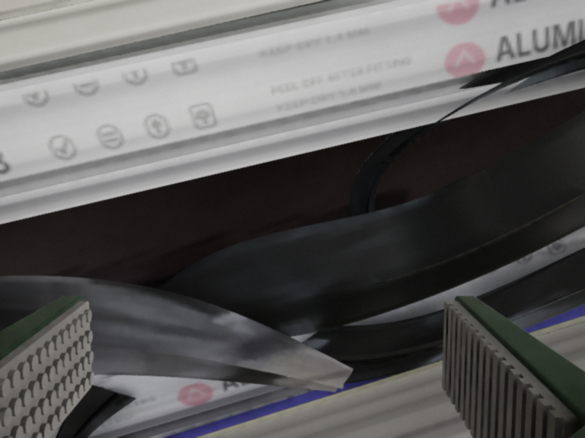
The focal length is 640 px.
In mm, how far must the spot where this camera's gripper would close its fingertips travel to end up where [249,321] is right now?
101

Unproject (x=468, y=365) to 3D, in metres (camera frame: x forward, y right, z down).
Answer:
(0.134, 0.037, 0.031)

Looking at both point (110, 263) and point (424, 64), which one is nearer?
point (424, 64)

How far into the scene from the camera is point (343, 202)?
1.176 ft

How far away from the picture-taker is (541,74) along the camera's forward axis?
284 millimetres

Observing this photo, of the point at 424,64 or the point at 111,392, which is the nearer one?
the point at 424,64

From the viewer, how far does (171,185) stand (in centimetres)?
33.2

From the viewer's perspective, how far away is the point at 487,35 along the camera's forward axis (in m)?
0.270

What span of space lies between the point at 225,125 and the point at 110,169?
5.1cm

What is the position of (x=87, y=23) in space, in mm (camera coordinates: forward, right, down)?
(239, -76, -73)

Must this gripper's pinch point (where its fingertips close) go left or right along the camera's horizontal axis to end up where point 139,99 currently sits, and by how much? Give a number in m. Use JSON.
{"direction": "left", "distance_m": 0.055}

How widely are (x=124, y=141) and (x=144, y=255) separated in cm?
10.3

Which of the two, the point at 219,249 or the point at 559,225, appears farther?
the point at 219,249

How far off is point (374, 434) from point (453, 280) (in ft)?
0.494

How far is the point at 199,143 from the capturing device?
0.274 meters

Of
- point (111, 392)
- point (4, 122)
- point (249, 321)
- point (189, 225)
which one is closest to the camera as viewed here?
point (4, 122)

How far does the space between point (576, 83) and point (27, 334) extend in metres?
0.259

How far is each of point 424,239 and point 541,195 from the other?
5.1 centimetres

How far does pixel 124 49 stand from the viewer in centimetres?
25.8

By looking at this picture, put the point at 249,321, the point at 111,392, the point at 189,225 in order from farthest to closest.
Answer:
the point at 189,225 → the point at 111,392 → the point at 249,321

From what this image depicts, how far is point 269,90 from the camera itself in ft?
0.861

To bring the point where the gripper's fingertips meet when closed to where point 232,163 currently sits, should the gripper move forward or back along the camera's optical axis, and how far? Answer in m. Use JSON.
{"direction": "forward", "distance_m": 0.105}

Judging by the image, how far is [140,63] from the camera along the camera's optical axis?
24.6 centimetres

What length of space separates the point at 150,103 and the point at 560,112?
23.2cm

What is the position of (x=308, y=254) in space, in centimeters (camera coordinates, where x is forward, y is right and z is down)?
(27.9, 0.7, 1.5)

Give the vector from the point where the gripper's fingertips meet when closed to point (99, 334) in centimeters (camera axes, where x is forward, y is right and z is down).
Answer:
(9.1, -7.3, 1.8)

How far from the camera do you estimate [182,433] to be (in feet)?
1.134
